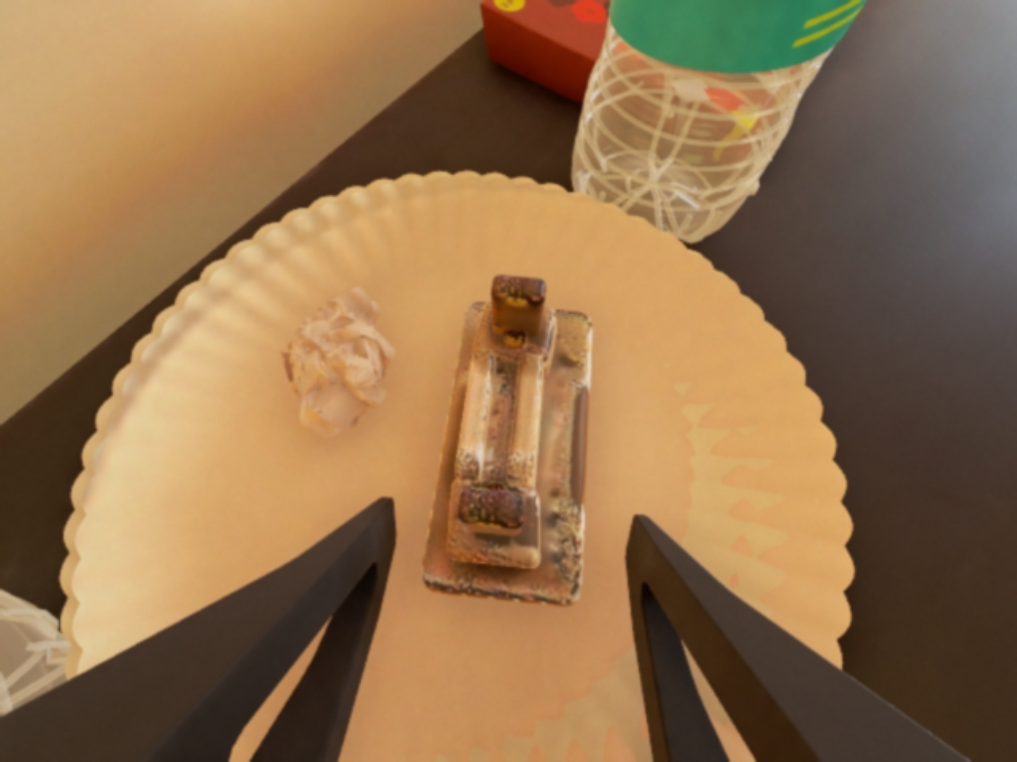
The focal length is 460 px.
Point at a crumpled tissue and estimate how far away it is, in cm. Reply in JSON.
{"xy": [328, 386], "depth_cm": 11.8}
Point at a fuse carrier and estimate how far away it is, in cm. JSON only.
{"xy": [506, 364], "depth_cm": 11.6}
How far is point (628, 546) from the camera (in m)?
0.112
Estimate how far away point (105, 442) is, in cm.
12.4
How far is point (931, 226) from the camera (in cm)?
19.0
